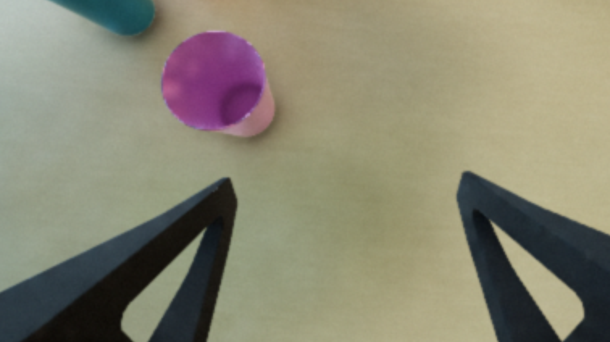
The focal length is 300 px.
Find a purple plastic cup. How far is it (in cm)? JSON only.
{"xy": [228, 79], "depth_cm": 28.7}
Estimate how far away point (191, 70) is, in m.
0.25
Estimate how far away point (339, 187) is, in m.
0.30
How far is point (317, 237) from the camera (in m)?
0.29
